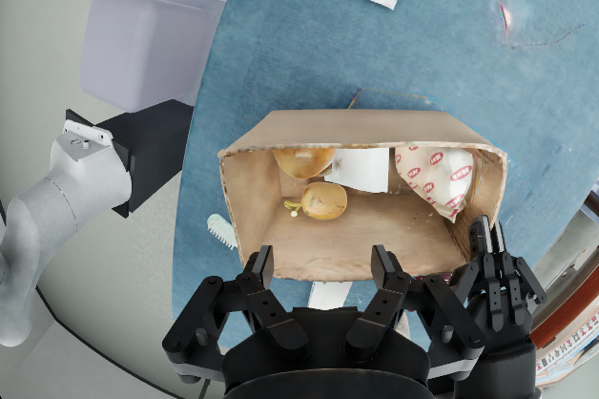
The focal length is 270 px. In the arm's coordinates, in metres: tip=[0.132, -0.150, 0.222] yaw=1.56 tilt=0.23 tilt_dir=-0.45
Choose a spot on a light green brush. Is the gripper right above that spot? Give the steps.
Light green brush: at (216, 220)
Spot straight below the gripper: (333, 161)
Error right in the image ≈ -0.192 m
Error up in the image ≈ -0.127 m
Image right, in the arm's axes = (cos(yaw), sin(yaw)) = (cos(1.56), sin(1.56)) = (0.011, 1.000)
Image up, in the arm's axes = (-sin(yaw), cos(yaw)) = (-1.000, 0.011)
Move = error right · image right + error up · image up = -0.192 · (0.011, 1.000) + (-0.127) · (-1.000, 0.011) = (0.125, -0.193) m
Goal = tip + move = (0.132, -0.150) + (0.125, -0.193) = (0.257, -0.343) m
Distance to move = √(0.125² + (-0.193)²) = 0.230 m
Lined up (within 0.02 m)? 0.230 ≥ 0.02, so no
